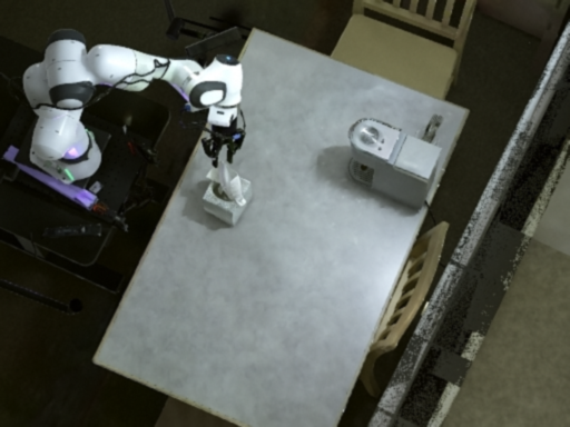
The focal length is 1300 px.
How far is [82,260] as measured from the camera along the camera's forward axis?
4.048 m

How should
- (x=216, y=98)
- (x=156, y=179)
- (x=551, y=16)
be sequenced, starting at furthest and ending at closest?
(x=156, y=179) → (x=551, y=16) → (x=216, y=98)

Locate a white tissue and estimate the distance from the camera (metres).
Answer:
[225,174], 3.864 metres

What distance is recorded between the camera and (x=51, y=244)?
4067 millimetres

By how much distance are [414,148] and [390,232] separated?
343 millimetres

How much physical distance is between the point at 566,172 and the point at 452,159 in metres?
0.821

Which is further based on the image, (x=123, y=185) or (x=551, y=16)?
(x=551, y=16)

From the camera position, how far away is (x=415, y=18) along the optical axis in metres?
4.502

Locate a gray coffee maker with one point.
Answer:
[386,149]

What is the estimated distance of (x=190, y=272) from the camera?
3.993 meters

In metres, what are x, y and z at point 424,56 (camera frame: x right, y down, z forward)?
(0.489, -0.551, 4.534)

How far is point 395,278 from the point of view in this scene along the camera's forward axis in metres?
3.974

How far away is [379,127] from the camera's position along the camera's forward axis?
3.802m

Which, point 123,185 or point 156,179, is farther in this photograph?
point 156,179

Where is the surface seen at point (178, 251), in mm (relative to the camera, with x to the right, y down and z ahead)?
(-330, 119, 4015)

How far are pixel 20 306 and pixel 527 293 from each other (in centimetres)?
185.5

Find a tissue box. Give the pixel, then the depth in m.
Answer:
(217,201), 3.924 m

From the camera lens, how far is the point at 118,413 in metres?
4.623

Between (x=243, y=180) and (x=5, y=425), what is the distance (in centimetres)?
139.4

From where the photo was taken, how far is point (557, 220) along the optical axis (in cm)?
451.7
